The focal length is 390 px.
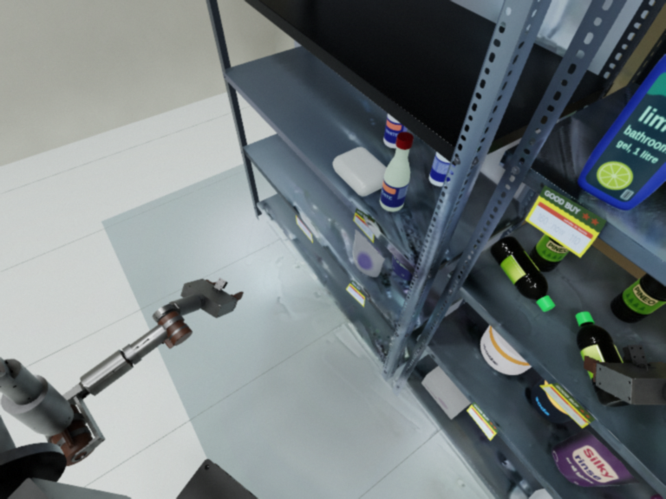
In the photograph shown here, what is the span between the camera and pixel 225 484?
1.11 m

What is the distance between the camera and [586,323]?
0.84 metres

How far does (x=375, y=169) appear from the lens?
1104 millimetres

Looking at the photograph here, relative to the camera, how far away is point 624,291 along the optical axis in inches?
34.24

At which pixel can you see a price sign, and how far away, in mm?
(584,226), 579 mm

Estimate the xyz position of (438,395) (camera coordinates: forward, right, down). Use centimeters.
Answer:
(147.3, 40.2, 55.8)

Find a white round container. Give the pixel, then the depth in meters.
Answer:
[499, 356], 1.135 meters

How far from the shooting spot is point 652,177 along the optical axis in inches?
20.08

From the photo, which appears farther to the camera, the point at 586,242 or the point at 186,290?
the point at 186,290

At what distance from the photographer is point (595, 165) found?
55.5 cm

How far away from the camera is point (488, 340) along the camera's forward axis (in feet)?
3.84

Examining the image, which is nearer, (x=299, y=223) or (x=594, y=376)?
(x=594, y=376)

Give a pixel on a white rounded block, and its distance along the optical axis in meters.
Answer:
[355,175], 1.091 meters

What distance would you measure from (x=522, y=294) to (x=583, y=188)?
1.226 ft

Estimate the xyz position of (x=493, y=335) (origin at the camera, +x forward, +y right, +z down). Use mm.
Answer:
(1124, 468, 251)

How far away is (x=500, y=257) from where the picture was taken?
3.069ft

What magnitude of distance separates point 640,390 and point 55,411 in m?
1.06

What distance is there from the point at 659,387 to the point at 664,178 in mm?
358

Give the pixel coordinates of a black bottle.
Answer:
(536,285)

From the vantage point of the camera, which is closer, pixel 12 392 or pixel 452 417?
pixel 12 392

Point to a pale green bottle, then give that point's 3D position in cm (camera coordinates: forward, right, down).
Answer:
[390,187], at (100.6, 15.0, -16.2)

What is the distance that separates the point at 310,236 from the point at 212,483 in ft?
2.95
